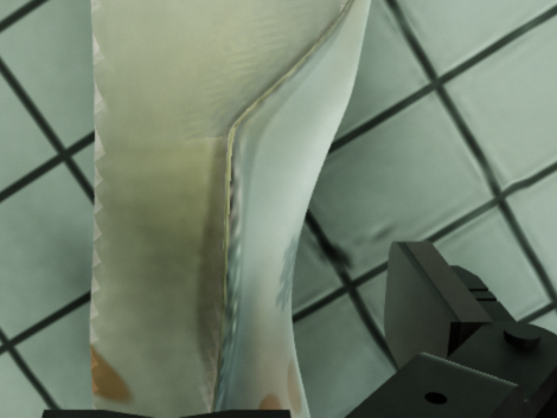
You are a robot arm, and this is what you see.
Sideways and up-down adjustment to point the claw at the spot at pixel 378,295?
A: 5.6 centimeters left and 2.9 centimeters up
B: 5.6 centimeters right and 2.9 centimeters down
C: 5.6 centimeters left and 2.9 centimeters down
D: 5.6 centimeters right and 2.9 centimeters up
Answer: B
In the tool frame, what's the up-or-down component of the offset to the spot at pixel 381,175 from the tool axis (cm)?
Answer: 0.5 centimeters up.
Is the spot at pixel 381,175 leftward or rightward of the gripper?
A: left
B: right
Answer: B
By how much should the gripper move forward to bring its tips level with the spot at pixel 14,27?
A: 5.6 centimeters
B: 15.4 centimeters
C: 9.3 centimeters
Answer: A
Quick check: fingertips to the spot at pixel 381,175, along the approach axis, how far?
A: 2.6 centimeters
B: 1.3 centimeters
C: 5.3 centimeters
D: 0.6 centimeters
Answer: C
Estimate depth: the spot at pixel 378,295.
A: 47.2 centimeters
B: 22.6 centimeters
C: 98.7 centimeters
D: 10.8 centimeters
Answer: B
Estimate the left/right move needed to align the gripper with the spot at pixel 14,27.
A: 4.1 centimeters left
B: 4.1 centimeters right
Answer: A
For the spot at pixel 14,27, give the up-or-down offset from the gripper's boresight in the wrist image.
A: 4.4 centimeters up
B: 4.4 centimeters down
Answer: A
